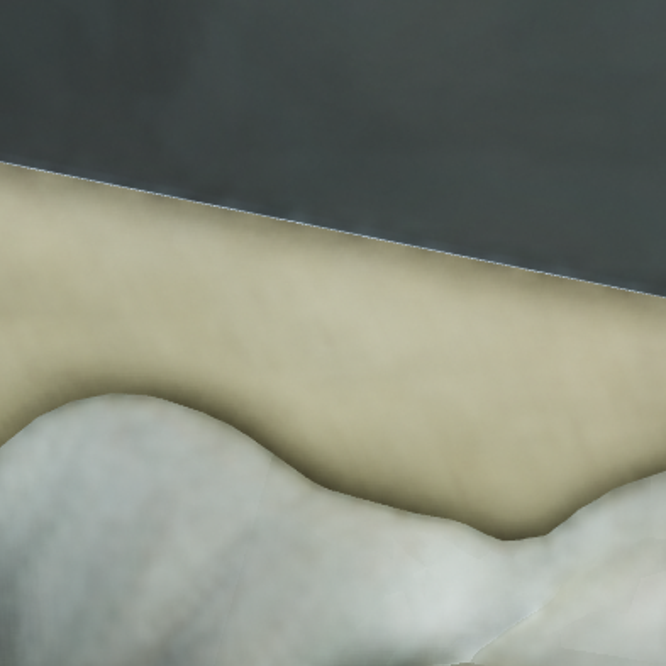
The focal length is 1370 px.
**Question:** How far back from the lens is point (349, 258)?
A: 14.6cm B: 7.9cm
**Answer:** A: 14.6cm

**Question:** Kindly provide the distance between point (349, 258) and point (366, 297). In centimeters, please.
**Answer:** 0.5cm.

**Question:** I'd like to know the distance between point (610, 363) and point (375, 273).
A: 4.9cm B: 2.7cm C: 8.9cm D: 1.5cm
**Answer:** B: 2.7cm

**Question:** what is distance between point (256, 587) and point (309, 565)
In centimeters, please.
**Answer:** 0.6cm.

**Question:** distance camera point (256, 587)
A: 14.0cm B: 7.4cm
**Answer:** A: 14.0cm

**Question:** Is point (455, 119) more than 6cm from where the picture was taken?
A: No B: Yes
**Answer:** B: Yes

